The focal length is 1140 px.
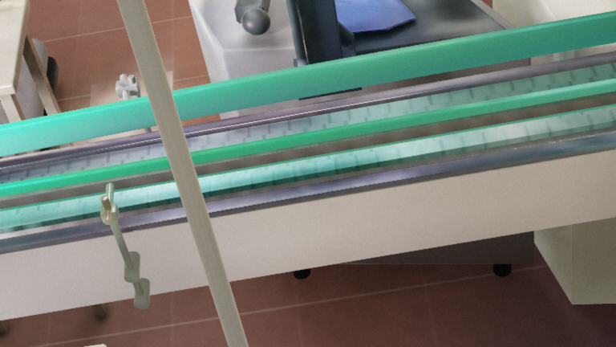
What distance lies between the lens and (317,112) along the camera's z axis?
1903mm

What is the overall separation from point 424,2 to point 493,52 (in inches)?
16.31

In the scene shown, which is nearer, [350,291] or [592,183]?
[592,183]

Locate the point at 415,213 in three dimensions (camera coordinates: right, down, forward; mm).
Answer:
(172, 63, 1818)

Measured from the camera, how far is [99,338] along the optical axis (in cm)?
270.0

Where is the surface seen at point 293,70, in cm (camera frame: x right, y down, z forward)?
(-2.4, -16.8, 185.2)

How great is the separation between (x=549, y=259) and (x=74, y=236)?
1.259 meters

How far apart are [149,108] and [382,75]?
38.5cm

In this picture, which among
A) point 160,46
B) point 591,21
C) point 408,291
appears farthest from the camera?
point 160,46

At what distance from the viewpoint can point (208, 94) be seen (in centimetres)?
186.0

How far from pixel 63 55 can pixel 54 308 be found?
1.748 meters

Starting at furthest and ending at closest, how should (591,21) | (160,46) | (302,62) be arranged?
(160,46) > (302,62) > (591,21)

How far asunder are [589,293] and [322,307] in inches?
24.01

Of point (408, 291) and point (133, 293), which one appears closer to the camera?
point (133, 293)

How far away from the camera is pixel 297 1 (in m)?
1.985

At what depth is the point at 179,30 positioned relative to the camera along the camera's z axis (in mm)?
3516

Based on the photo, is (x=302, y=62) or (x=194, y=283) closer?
(x=194, y=283)

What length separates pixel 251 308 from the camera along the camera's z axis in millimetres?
2696

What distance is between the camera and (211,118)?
126.03 inches

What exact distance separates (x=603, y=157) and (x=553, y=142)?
0.081m

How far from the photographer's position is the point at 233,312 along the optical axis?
1010 mm

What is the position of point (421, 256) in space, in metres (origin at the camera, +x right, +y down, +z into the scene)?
(0.261, 0.191, 2.614)

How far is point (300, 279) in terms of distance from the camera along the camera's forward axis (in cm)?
273.9
